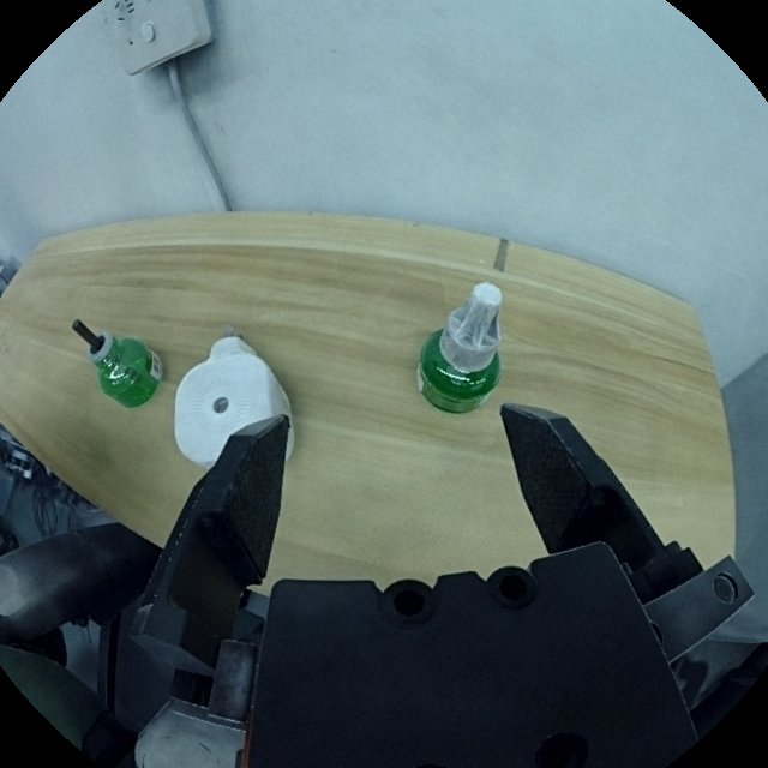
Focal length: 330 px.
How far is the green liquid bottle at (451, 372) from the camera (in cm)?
17.1
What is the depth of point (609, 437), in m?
0.177
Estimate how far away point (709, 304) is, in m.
0.231
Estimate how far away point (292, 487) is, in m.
0.167
